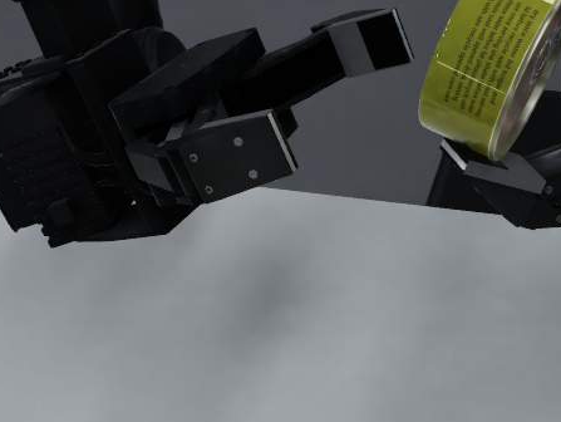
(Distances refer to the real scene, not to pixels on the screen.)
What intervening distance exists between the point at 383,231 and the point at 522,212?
323 millimetres

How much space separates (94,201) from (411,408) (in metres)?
0.238

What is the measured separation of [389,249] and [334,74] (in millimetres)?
241

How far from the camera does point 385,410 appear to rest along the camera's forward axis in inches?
25.41

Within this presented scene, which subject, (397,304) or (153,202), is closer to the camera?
(153,202)

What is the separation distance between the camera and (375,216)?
74.7 centimetres

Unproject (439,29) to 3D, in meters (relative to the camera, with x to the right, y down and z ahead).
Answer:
(0.319, -0.362, 2.055)

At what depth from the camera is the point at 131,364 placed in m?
0.712

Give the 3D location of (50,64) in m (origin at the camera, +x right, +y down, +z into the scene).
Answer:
(-0.111, -0.071, 0.507)

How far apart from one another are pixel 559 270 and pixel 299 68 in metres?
0.275

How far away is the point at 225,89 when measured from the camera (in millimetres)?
482

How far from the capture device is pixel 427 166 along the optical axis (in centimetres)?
182.9

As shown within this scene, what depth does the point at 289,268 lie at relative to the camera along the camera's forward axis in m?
0.735

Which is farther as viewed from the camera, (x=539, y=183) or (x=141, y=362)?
(x=141, y=362)

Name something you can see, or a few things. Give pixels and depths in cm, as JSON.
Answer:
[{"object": "round can", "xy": [475, 84], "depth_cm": 37.3}]

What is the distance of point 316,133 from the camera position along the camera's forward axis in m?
1.942

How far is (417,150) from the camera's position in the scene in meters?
1.859
